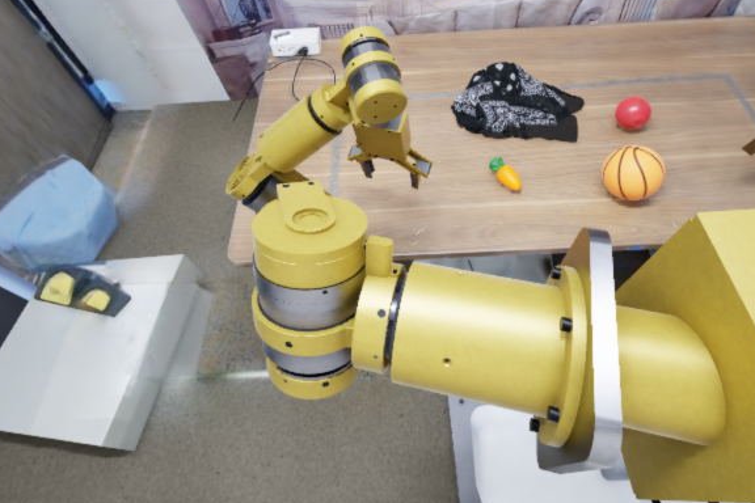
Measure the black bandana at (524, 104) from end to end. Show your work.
Real span ≈ 27.6 cm
Opposite edges: (462, 93), (571, 113)
Span in the image = √((571 − 462)² + (113 − 93)²) = 111 px
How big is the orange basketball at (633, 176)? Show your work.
Real span ≈ 11.3 cm
Opposite edges: (633, 145), (633, 200)
Span in the image = 200 − 145 = 55 px
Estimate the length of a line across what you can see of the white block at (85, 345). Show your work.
Real span ≈ 54.8 cm
Opposite edges: (18, 319), (163, 376)
Span in the image = √((163 − 18)² + (376 − 319)²) = 156 px
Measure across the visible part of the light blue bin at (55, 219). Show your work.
Real span ≈ 46.6 cm
Opposite edges: (22, 268), (89, 171)
Span in the image = √((89 − 22)² + (268 − 171)²) = 118 px
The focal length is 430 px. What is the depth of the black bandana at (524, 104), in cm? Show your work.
Depth = focal length × real span ÷ span in the image = 430 × 27.6 ÷ 111 = 106.9 cm
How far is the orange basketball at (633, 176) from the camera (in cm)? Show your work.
Depth = focal length × real span ÷ span in the image = 430 × 11.3 ÷ 55 = 88.3 cm
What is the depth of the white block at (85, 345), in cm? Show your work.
Depth = focal length × real span ÷ span in the image = 430 × 54.8 ÷ 156 = 151.1 cm
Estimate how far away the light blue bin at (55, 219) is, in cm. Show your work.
Depth = focal length × real span ÷ span in the image = 430 × 46.6 ÷ 118 = 169.8 cm
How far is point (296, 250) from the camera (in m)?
0.317
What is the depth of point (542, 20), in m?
1.313
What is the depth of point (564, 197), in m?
0.963
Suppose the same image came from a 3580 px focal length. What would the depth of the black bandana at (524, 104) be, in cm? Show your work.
Depth = focal length × real span ÷ span in the image = 3580 × 27.6 ÷ 111 = 890.2 cm
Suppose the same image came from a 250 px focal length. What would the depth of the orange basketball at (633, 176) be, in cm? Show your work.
Depth = focal length × real span ÷ span in the image = 250 × 11.3 ÷ 55 = 51.4 cm
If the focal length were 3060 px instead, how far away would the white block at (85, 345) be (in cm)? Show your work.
Depth = focal length × real span ÷ span in the image = 3060 × 54.8 ÷ 156 = 1074.9 cm
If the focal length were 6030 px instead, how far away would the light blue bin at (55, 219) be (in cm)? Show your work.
Depth = focal length × real span ÷ span in the image = 6030 × 46.6 ÷ 118 = 2381.3 cm
